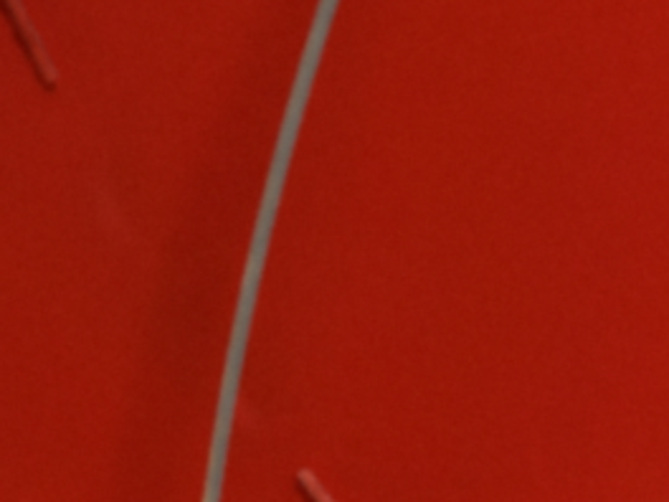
From the camera, how far is pixel 3,348 in m? Round it. Answer: 0.12 meters
Estimate the distance from the camera to pixel 252,72. (Unit: m) Round it. Answer: 0.11 meters
Checking: how far is pixel 477,173 from my camera right now in m? Round it. Answer: 0.12 meters
How far from the camera would you say pixel 609,82 is in m? Round it. Answer: 0.11 meters
Pixel 477,485 — depth in m? Round it. Answer: 0.13 meters
At what distance from the camera does pixel 452,330 appear in m? Round it. Answer: 0.12 meters
